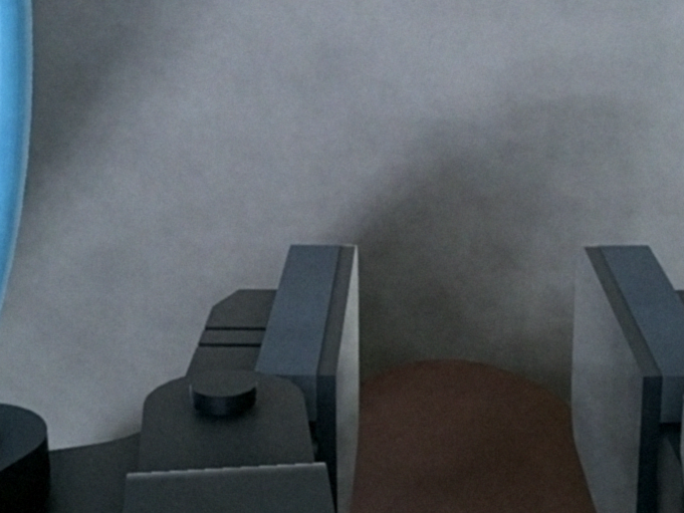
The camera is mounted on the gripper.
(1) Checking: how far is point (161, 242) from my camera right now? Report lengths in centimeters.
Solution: 25.6
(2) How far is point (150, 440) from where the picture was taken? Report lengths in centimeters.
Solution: 10.8
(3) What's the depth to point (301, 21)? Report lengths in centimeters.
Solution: 24.0
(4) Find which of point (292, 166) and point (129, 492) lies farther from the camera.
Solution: point (292, 166)
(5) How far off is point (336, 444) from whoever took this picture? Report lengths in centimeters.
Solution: 12.3
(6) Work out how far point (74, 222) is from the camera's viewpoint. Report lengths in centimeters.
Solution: 25.5
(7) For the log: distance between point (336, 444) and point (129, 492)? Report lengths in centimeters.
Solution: 3.6
